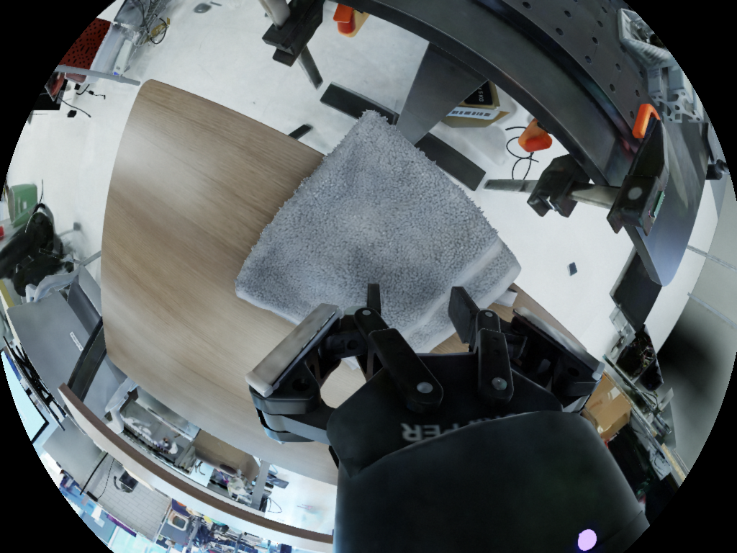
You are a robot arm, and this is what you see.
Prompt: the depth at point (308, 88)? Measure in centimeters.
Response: About 72.3 cm.

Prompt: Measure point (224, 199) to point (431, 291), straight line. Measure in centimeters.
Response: About 18.6 cm.

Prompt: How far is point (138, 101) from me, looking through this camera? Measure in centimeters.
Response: About 14.7 cm.

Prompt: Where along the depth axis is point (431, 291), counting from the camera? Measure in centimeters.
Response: About 18.8 cm.

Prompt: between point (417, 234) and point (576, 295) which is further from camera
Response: Point (576, 295).

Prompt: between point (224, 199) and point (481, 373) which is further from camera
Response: Point (224, 199).

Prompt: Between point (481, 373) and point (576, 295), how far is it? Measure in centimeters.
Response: About 133.6 cm.

